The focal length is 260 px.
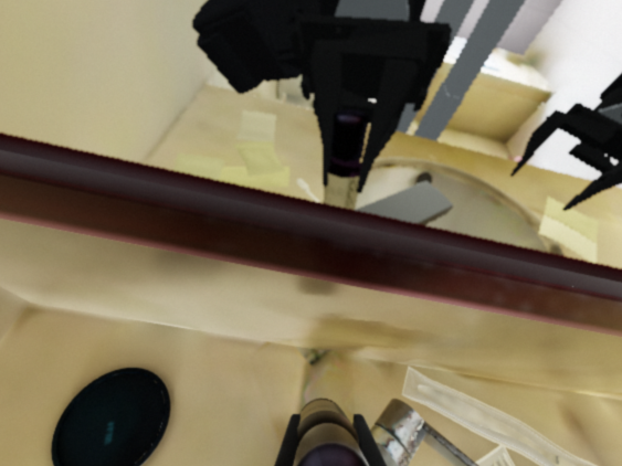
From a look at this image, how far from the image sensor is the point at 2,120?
0.292 feet

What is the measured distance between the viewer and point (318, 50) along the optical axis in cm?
6.2

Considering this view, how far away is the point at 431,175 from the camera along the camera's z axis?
0.085 m

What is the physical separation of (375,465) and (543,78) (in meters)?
0.113

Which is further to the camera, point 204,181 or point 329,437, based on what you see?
point 204,181

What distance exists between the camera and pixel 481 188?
8.7cm

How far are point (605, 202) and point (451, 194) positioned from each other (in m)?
0.049

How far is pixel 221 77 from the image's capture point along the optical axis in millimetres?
70

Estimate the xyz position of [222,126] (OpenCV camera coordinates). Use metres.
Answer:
(-0.027, -0.032, 0.081)

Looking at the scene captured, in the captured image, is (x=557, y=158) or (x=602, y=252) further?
(x=602, y=252)

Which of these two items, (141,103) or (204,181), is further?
(204,181)

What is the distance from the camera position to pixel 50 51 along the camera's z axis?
0.230 feet

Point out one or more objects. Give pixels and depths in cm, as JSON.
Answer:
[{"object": "black round disc", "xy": [113, 429], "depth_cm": 22.1}, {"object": "long toothbrush packet", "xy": [445, 399], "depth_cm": 27.2}]

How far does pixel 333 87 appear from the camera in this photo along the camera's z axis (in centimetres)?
6.8

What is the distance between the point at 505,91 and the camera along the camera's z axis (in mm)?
64

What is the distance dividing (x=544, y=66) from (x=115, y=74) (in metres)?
0.106

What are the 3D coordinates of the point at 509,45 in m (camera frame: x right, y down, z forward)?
(0.043, -0.040, 0.057)
